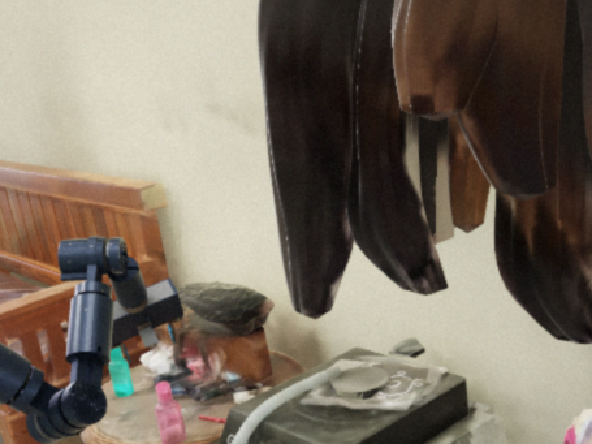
- How much farther off is the black bag at 230,300 than the printed plastic bag at 411,382? (Unit: m) No need to be exact.
- That's about 0.4 m.
- Which one is more in the foreground, the green bottle at 115,363 or the grey hose at 322,376?
- The grey hose is nearer the lens.
- How far do you reckon the green bottle at 115,363 is from the surface at 211,300? (Unit: m) No need to be exact.
- approx 0.3 m
- how far away is the grey hose at 322,376 from the black bag at 230,300
(Unit: m) No need to be exact.
- Just about 0.4 m.
- Compute the depth of the pink bottle at 174,422 in camera coordinates. (Unit: m) No need to be exact.
- 1.9 m.
- Please compare the surface at 211,300 and the surface at 87,276 and say which is nearer to the camera.
- Should be the surface at 87,276.
- Depth to the surface at 195,395, please. (Unit: m) No need to be exact.
- The surface at 195,395 sits about 2.1 m away.
